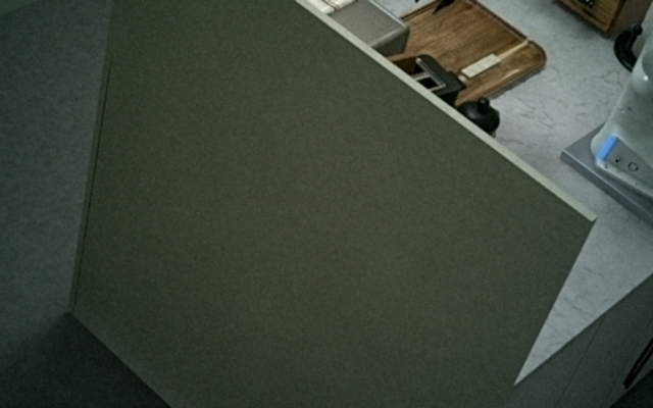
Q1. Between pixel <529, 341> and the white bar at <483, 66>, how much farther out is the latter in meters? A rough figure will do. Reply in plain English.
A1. It's 0.8 m deeper.

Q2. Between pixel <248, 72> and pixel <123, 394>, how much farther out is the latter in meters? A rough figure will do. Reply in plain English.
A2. It's 0.7 m deeper.

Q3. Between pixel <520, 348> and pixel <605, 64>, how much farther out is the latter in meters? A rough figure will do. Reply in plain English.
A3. It's 0.9 m deeper.

